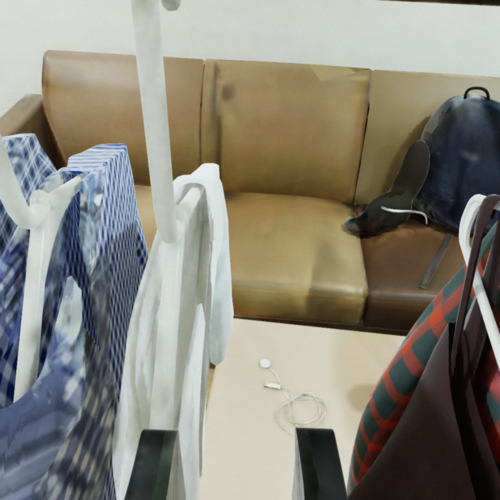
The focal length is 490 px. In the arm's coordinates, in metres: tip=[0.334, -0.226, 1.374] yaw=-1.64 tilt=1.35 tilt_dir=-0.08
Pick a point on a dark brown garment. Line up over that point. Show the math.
Dark brown garment: pixel (458, 445)
Spot straight below the gripper: below the image
Gap right in the image ≈ 0.150 m
Gap up in the image ≈ 0.126 m
Image right, in the arm's axes = (cos(yaw), sin(yaw)) = (cos(-1.64), sin(-1.64)) = (-0.069, -0.998)
Image up, in the arm's axes = (-sin(yaw), cos(yaw)) = (0.998, -0.069)
Move = gap right × image right + gap up × image up = 0.150 × (-0.069, -0.998) + 0.126 × (0.998, -0.069) = (0.115, -0.158) m
Target = tip + move = (0.334, -0.226) + (0.115, -0.158) = (0.449, -0.384) m
Length of the move = √(0.115² + (-0.158)²) = 0.195 m
Already lined up (within 0.02 m)? 0.195 ≥ 0.02, so no
